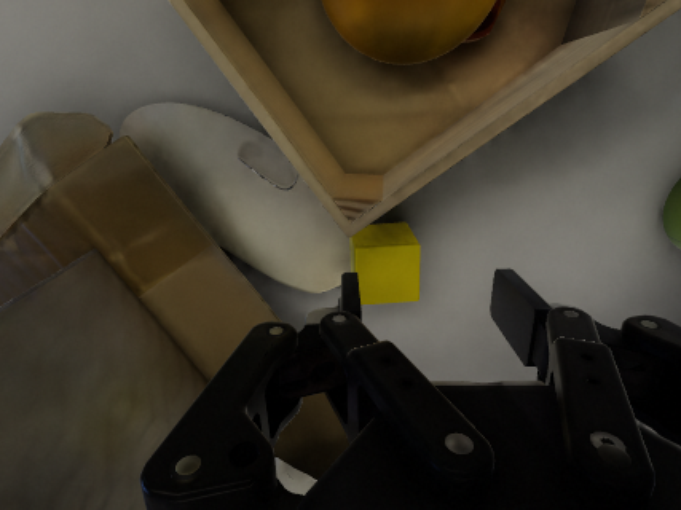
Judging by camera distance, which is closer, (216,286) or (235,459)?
(235,459)

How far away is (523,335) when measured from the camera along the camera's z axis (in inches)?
5.44

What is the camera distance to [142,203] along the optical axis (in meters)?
0.177

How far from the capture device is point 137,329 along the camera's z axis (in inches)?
6.81

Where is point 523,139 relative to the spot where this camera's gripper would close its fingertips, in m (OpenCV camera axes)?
(0.052, -0.068, 0.023)

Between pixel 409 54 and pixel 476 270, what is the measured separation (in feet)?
0.375

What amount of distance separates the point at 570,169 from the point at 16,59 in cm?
27.8

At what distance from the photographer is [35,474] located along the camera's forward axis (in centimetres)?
11.7

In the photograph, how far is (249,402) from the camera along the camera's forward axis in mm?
92

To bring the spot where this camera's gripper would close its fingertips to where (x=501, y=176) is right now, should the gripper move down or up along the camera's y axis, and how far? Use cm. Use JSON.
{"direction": "up", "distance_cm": 5.2}

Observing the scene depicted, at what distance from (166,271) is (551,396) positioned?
0.158m

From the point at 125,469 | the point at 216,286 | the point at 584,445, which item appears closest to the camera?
the point at 584,445

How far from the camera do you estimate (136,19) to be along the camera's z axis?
190mm

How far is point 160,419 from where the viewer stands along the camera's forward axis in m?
0.161

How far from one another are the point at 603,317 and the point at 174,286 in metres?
0.223

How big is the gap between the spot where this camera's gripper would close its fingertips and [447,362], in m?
0.091

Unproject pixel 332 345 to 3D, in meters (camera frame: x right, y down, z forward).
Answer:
(-0.002, 0.025, 0.112)

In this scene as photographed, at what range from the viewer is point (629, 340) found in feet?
0.379

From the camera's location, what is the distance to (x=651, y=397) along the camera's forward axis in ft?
0.393

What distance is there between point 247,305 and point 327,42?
12.7 centimetres

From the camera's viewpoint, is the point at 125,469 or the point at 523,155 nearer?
the point at 125,469

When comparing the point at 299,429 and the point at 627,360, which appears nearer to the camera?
the point at 627,360

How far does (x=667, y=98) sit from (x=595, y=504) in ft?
0.627

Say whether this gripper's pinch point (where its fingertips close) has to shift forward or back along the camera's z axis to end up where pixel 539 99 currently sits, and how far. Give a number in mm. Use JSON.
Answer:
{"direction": "back", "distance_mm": 39}

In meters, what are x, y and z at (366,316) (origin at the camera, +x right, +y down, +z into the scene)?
(0.015, 0.035, 0.236)

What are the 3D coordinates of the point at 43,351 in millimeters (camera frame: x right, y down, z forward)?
(-100, 32, 136)

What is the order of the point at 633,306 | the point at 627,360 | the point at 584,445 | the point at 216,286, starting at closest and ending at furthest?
the point at 584,445, the point at 627,360, the point at 216,286, the point at 633,306
